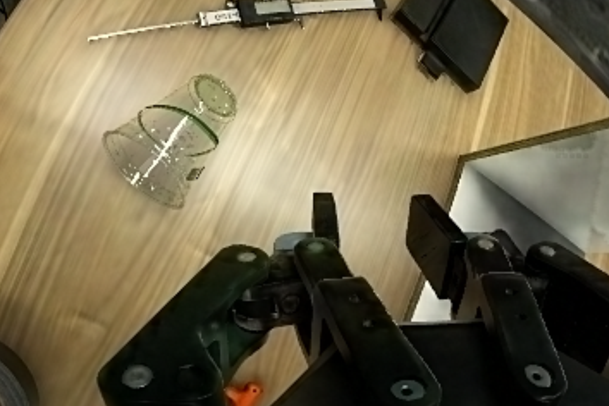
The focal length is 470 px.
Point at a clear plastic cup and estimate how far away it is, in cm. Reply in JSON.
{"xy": [157, 135], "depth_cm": 35.6}
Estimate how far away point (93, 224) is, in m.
0.405
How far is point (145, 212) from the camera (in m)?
0.424
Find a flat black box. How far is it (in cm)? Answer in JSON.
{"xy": [429, 11], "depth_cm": 54.9}
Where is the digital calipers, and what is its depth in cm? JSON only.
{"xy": [264, 7], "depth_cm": 47.8}
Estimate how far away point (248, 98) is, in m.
0.475
